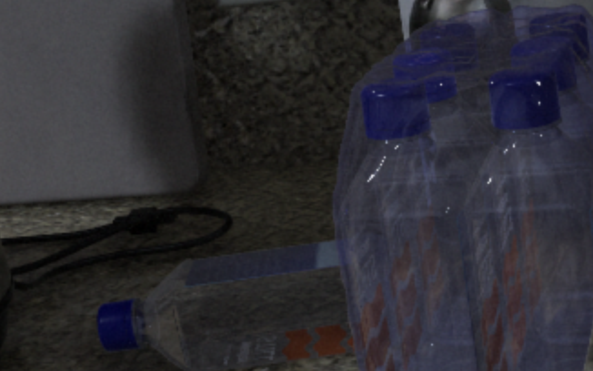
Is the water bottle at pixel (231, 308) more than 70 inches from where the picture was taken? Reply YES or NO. NO
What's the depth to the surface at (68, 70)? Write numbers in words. forty-five inches
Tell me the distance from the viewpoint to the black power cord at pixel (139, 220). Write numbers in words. forty-one inches
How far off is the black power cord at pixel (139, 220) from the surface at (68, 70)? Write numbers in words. eight inches
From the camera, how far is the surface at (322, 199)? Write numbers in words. forty-two inches
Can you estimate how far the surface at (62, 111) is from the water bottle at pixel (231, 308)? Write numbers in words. nineteen inches
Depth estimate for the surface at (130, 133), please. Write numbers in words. forty-five inches
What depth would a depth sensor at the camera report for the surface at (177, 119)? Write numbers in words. forty-four inches
